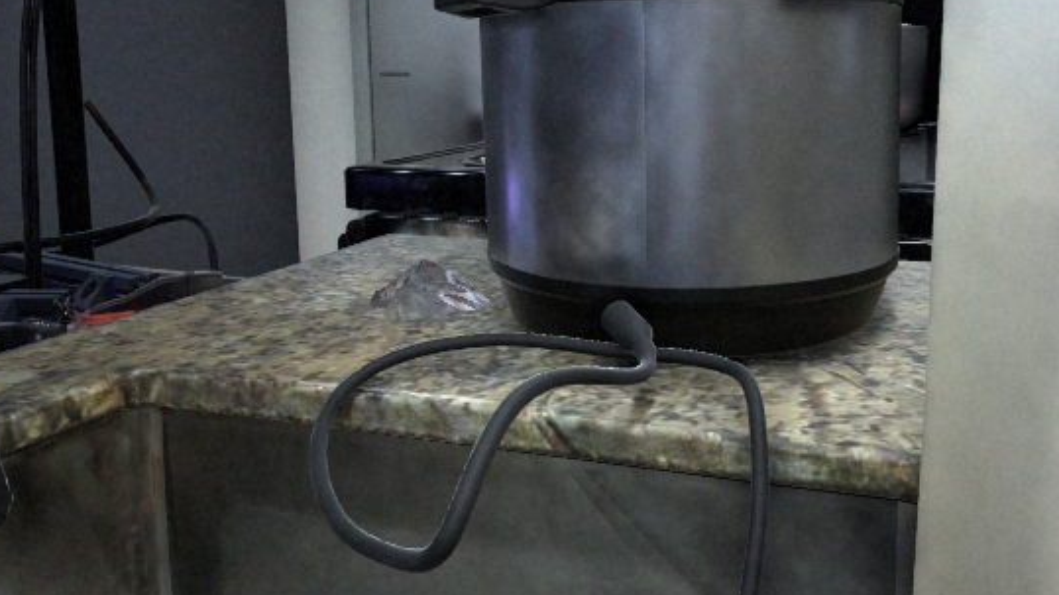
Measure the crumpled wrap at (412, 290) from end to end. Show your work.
Actual size ≈ 6.2 cm
Endpoints: (371, 298), (469, 281)
Apparent size = √((469 − 371)² + (298 − 281)²) = 99 px
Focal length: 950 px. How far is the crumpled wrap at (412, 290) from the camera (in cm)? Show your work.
Distance = focal length × actual size ÷ apparent size = 950 × 6.2 ÷ 99 = 59.5 cm
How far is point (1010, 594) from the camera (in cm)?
20.8
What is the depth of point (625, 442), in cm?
39.8
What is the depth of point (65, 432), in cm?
44.1
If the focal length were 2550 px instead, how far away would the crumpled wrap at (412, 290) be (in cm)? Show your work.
Distance = focal length × actual size ÷ apparent size = 2550 × 6.2 ÷ 99 = 159.7 cm
